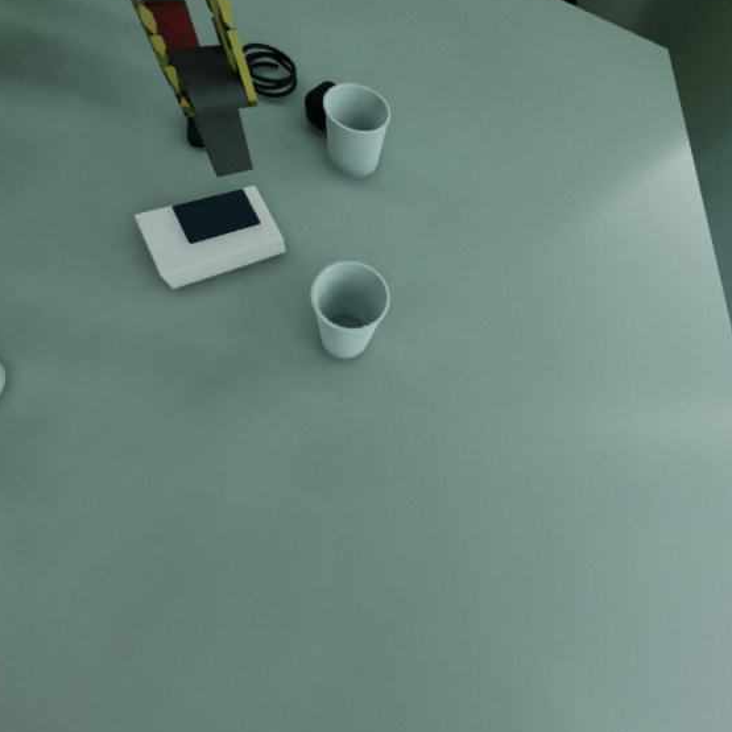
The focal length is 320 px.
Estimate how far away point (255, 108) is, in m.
0.37
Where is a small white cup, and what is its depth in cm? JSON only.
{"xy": [351, 114], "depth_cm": 36.0}
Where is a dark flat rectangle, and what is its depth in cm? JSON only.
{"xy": [242, 213], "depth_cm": 29.4}
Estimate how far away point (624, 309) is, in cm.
40.6
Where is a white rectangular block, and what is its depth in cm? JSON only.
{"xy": [228, 249], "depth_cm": 28.5}
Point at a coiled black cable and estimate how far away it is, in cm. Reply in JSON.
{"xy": [293, 73], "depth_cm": 37.5}
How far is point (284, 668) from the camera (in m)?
0.22
